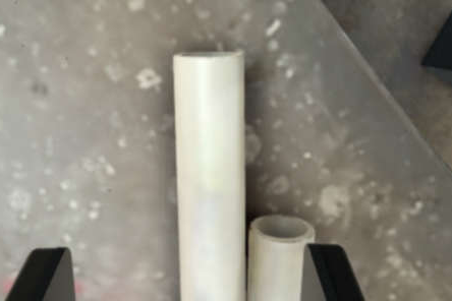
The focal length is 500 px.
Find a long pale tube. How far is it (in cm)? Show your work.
Position in the image: (207, 171)
Edge pixels: (177, 176), (245, 176)
Apparent size = 245 − 177 = 68 px
Real size ≈ 2.2 cm
Depth = focal length × real size / apparent size = 500 × 2.2 / 68 = 16.2 cm
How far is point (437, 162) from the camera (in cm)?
18.7
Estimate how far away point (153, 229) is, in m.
0.175
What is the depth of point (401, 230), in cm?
19.0
